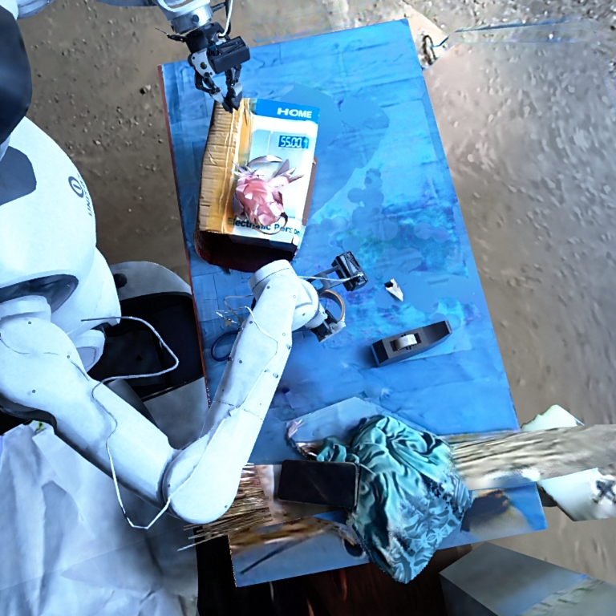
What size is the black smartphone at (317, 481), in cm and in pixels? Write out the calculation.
True size ≈ 15.2 cm
Endpoints: (279, 479), (357, 485)
Size in pixels = sqrt((357 - 279)^2 + (485 - 479)^2) = 78 px
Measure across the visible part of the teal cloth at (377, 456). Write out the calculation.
True size ≈ 32.8 cm
Endpoints: (341, 401), (437, 547)
Size in pixels = sqrt((437 - 341)^2 + (547 - 401)^2) = 175 px
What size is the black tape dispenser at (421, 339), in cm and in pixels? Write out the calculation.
True size ≈ 16.2 cm
Endpoints: (374, 355), (452, 329)
Size in pixels = sqrt((452 - 374)^2 + (355 - 329)^2) = 82 px
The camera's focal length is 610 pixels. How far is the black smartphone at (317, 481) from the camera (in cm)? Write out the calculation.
Distance from the camera = focal length * true size / size in pixels = 610 * 15.2 / 78 = 118.9 cm
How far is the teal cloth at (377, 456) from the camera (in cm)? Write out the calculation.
Distance from the camera = focal length * true size / size in pixels = 610 * 32.8 / 175 = 114.3 cm
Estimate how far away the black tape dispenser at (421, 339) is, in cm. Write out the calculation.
Distance from the camera = focal length * true size / size in pixels = 610 * 16.2 / 82 = 120.5 cm
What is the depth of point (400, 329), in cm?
128.4
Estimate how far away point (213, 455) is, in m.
0.847
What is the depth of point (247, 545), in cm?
117.0
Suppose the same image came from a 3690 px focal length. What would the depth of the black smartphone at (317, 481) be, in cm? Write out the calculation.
Distance from the camera = focal length * true size / size in pixels = 3690 * 15.2 / 78 = 719.1 cm
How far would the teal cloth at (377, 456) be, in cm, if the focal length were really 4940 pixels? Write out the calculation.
Distance from the camera = focal length * true size / size in pixels = 4940 * 32.8 / 175 = 925.9 cm
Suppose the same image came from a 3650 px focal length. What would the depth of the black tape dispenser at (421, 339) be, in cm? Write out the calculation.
Distance from the camera = focal length * true size / size in pixels = 3650 * 16.2 / 82 = 721.1 cm
